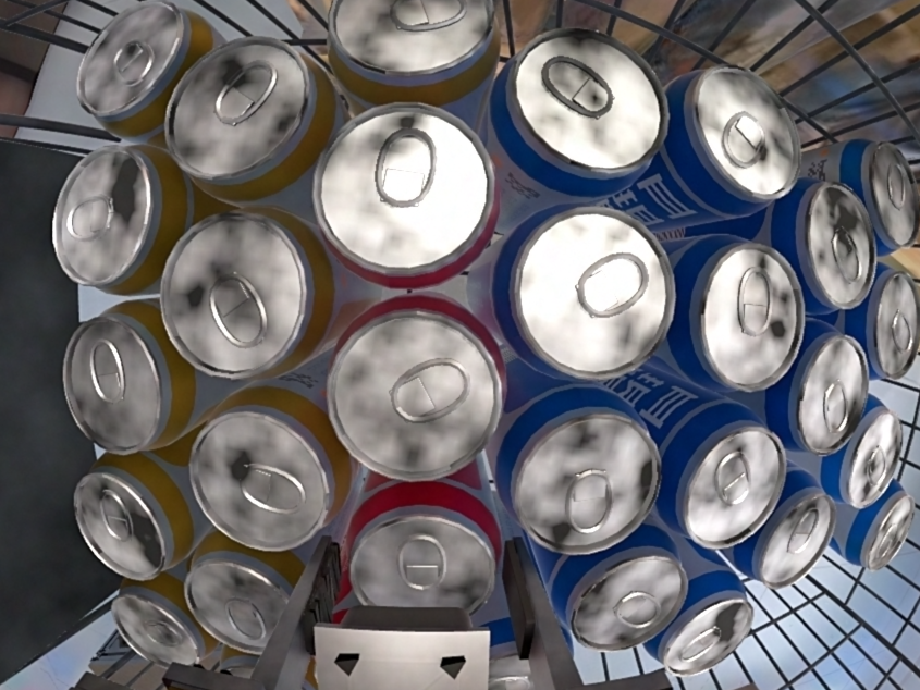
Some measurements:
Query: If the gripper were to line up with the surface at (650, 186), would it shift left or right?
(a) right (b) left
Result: (a) right
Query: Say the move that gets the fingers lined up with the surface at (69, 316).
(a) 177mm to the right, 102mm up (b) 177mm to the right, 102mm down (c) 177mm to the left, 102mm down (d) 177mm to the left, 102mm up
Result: (d) 177mm to the left, 102mm up
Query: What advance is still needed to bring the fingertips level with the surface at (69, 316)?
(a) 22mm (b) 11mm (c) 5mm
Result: (a) 22mm
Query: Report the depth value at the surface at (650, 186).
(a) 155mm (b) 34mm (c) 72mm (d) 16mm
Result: (a) 155mm
